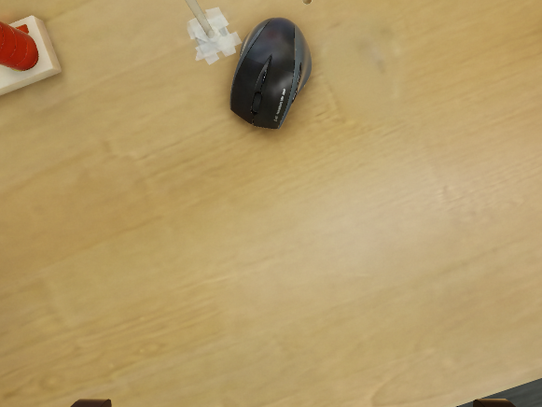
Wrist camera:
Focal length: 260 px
What move in the plane at right angles to the fingers makes the tool tip face the black computer mouse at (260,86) head-on? -> Centering the claw on the black computer mouse means moving it 2.1 cm left and 15.5 cm up.
Identify whether the surface at (305,128) is left or right of the gripper in the image. -> From the hand's current position, the surface at (305,128) is to the right.
does the surface at (427,221) fall within 50 cm of gripper tips -> Yes.
Tell me the distance from the camera to the black computer mouse. -> Looking through the camera, the black computer mouse is about 23.2 cm away.
Determine the axial distance between the fingertips and the surface at (305,128). -> Moving straight along its axis, the tool tip reaches the level of the surface at (305,128) after 18.2 cm.
Relative to the claw's center line in the wrist camera, how far up or down is the surface at (305,128)? -> On the wrist cam picture, the surface at (305,128) is away from where the fingers aim, vertically, by 12.7 cm up.
